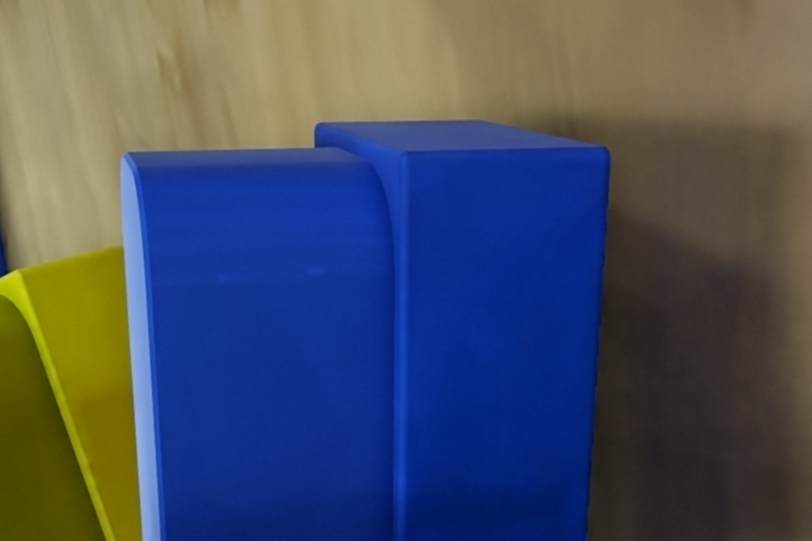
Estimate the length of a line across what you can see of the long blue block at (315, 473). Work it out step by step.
True size ≈ 4.1 cm
Endpoints: (138, 473), (591, 473)
Size in the image = 591 − 138 = 453 px
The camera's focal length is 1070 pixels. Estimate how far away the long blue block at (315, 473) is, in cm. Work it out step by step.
Distance = focal length × true size / size in the image = 1070 × 4.1 / 453 = 9.7 cm
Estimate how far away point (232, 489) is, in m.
0.091
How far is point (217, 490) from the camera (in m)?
0.090
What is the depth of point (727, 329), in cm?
12.4
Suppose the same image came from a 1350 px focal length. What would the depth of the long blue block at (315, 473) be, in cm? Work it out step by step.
Distance = focal length × true size / size in the image = 1350 × 4.1 / 453 = 12.2 cm
